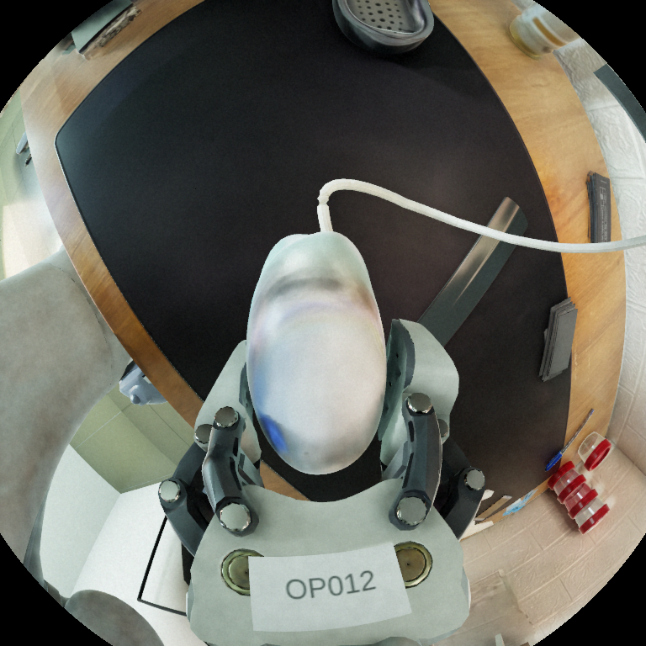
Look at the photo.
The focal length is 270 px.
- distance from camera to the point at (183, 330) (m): 0.212
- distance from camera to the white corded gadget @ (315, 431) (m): 0.079
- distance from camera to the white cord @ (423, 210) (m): 0.138
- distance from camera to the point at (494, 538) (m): 0.368
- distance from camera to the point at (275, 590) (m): 0.038
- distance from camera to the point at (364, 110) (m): 0.156
